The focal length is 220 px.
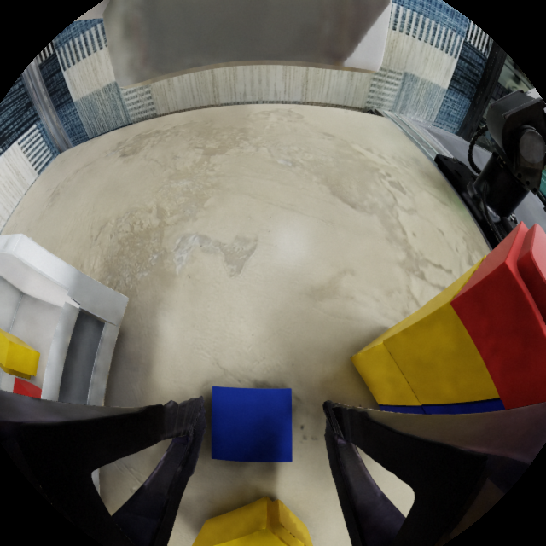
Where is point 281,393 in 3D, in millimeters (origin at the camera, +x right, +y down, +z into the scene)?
(3, 48, 79)

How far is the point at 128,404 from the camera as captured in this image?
90 millimetres

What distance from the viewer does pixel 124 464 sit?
0.07 m

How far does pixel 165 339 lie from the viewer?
0.364ft

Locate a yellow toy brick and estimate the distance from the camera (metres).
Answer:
[440, 363], 0.048 metres

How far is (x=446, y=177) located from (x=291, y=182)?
0.23 meters

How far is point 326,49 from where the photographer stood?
0.038 feet

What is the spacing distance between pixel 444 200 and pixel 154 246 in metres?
0.28

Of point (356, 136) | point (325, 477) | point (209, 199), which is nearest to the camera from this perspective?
point (325, 477)

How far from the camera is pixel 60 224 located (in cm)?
15.9

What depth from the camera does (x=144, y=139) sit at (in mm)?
239

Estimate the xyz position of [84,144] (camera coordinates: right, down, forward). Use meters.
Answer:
(-0.374, -0.255, 0.273)

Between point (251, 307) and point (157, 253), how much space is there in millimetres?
78

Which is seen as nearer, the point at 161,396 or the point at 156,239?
the point at 161,396

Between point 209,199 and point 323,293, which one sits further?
point 209,199

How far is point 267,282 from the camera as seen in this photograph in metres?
0.13

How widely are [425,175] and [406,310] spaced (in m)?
0.19

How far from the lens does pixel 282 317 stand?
0.391 ft

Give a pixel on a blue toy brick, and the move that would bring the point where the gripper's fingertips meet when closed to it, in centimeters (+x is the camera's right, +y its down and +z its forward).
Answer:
[245,432], offset (-0.7, 0.3, 0.1)
